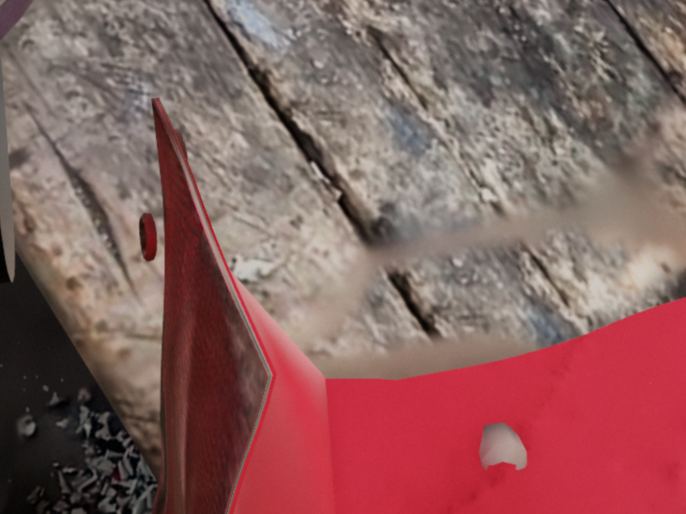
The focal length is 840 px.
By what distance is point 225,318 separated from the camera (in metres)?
0.206

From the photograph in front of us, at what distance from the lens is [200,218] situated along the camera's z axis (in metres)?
0.218

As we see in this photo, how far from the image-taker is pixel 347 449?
0.302m

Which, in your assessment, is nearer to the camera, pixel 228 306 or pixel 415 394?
pixel 228 306

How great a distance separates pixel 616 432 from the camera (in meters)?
0.333

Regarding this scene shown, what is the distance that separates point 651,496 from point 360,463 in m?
0.115

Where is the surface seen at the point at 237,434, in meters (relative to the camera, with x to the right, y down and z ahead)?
(-0.025, 0.042, 0.198)

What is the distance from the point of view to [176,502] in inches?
9.69

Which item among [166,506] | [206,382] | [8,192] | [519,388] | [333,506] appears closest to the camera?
[8,192]

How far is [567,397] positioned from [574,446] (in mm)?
20

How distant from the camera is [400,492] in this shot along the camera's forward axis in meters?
0.311

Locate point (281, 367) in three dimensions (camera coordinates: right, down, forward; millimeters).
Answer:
(-21, 37, 281)

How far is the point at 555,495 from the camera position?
12.58 inches

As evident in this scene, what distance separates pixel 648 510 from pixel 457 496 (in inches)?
2.88

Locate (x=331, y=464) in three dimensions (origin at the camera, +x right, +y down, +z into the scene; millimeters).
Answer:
(-4, 73, 297)

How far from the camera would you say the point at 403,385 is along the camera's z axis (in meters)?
0.329

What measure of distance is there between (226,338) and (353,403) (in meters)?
0.116

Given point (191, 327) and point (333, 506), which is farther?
point (333, 506)

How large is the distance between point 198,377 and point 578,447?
6.86 inches

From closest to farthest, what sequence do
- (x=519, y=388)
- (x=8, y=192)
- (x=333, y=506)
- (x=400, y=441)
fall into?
(x=8, y=192) < (x=333, y=506) < (x=400, y=441) < (x=519, y=388)

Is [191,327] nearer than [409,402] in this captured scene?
Yes

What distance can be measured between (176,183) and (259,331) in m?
0.065

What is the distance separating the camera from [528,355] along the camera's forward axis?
1.136 ft
